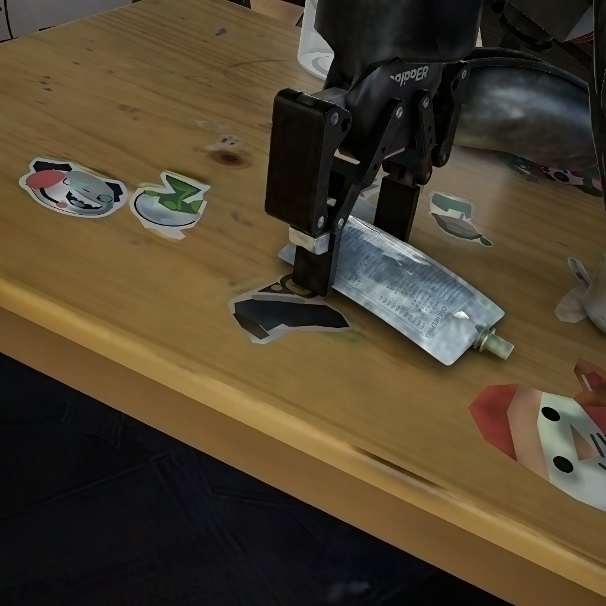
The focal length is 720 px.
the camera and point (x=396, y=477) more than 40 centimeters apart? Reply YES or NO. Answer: NO.
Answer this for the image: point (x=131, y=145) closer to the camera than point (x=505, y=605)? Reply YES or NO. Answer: YES.
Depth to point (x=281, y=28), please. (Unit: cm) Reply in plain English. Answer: Roughly 70.8 centimeters.
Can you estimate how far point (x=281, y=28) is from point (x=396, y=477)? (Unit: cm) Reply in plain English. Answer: It's about 54.2 centimeters.
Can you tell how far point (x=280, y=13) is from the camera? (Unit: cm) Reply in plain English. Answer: Point (x=280, y=13) sits about 162.9 centimeters away.
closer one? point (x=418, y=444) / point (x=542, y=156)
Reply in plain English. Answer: Point (x=418, y=444) is nearer the lens.
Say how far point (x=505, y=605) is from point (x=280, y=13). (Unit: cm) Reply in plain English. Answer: approx 130.3 centimeters
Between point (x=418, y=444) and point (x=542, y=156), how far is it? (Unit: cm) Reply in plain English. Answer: About 32.6 centimeters, straight-line.
